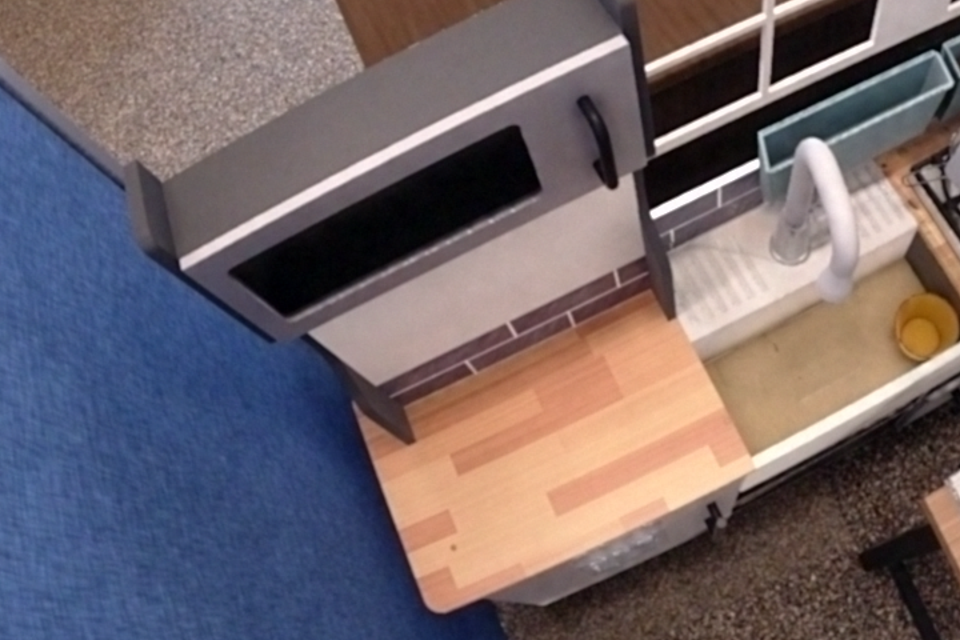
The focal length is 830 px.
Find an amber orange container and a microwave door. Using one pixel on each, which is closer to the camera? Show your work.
Amber orange container: pixel (927, 328), depth ≈ 91.9 cm
Microwave door: pixel (514, 178), depth ≈ 57.8 cm
Comparison: 57.8 < 91.9
Answer: microwave door
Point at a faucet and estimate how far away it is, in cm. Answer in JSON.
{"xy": [819, 159], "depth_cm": 68.7}
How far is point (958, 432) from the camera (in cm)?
125.3
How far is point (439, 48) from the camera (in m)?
0.53
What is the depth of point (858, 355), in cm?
94.0
